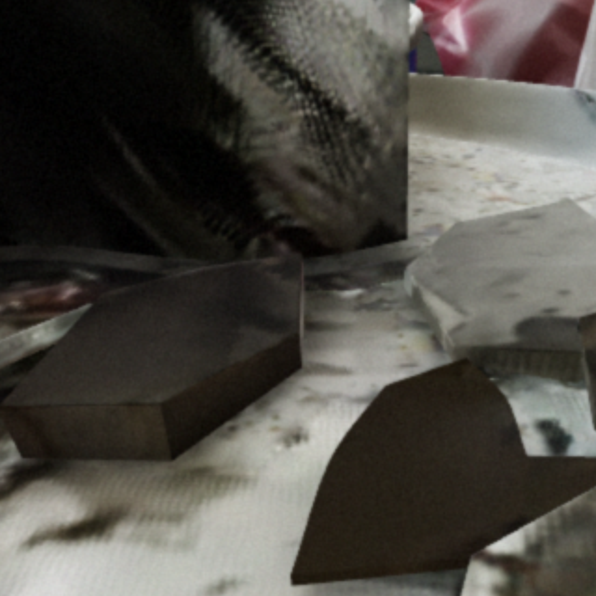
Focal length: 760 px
Which of the dark angular block at pixel (121, 384) and the black cover at pixel (121, 40) is at the greater distance from the camera? Use a full sentence.
Given the dark angular block at pixel (121, 384) and the black cover at pixel (121, 40), the farther one from the lens is the black cover.
What's the z-distance of the light gray angular slab at pixel (481, 282) from the camera? Use a full sentence.
The light gray angular slab at pixel (481, 282) lies at roughly 17.8 cm from the camera.
Estimate the distance from the camera to the surface at (539, 509). Use a full sentence.
By my estimate, the surface at (539, 509) is 10.4 cm from the camera.
How far does the camera sit from the surface at (388, 49)? Use a full sentence.
From the lens, the surface at (388, 49) is about 19.7 cm away.
How much further away from here is the surface at (257, 41) than the surface at (423, 503)? Use a full sentence.
Seen from the camera, the surface at (257, 41) lies further off than the surface at (423, 503) by about 7.8 cm.
What depth does the camera see the surface at (136, 110) at? Use a full sentence.
In camera coordinates, the surface at (136, 110) has a depth of 20.2 cm.
Tell me the distance between the camera and the surface at (313, 92). Use a full sentence.
Relative to the camera, the surface at (313, 92) sits at a depth of 19.5 cm.
What's the distance between the light gray angular slab at pixel (481, 282) and the surface at (388, 49)? Use a full sentence.
A straight line from the light gray angular slab at pixel (481, 282) to the surface at (388, 49) would be 6.5 cm long.
